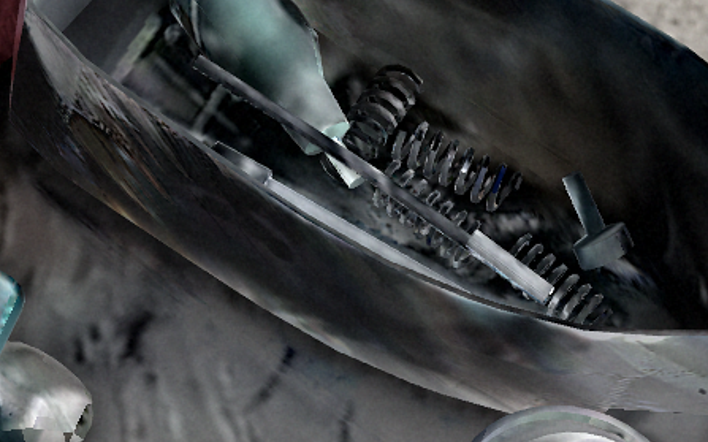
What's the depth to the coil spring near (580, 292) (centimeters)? 95.3
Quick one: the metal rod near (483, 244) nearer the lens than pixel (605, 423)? no
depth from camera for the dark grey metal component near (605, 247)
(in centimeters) 96.3
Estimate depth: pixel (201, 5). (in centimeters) 97.2
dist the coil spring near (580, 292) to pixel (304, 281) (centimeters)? 10.5
